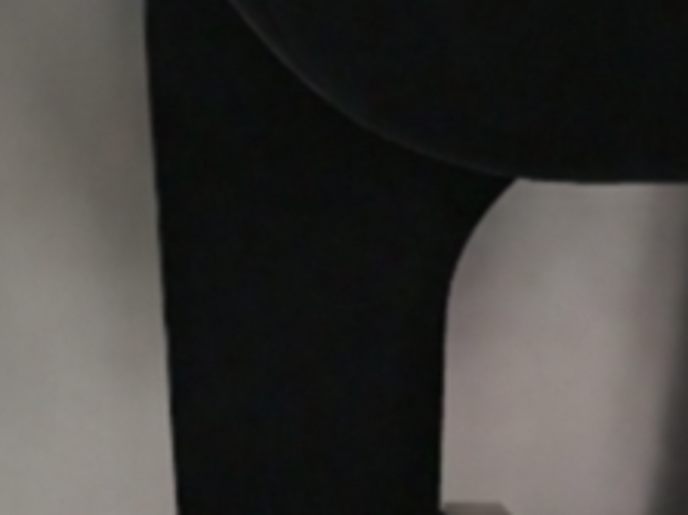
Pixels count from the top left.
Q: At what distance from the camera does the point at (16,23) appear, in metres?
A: Maybe 0.141 metres.
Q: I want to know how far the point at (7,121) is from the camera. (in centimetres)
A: About 14.5 centimetres from the camera.
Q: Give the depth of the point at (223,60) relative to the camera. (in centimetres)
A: 8.3 centimetres from the camera.
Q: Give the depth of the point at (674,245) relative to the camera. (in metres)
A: 0.149 metres, roughly.
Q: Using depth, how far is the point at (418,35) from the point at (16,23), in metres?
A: About 0.085 metres apart.
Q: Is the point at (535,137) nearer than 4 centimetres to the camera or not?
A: No.
